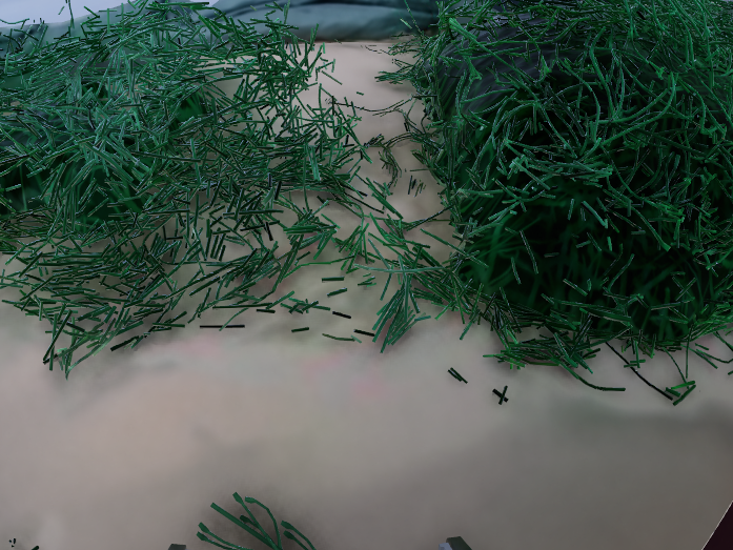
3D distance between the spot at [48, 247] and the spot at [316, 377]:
0.190 m
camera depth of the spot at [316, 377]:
0.255 m
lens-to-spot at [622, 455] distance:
0.237 m
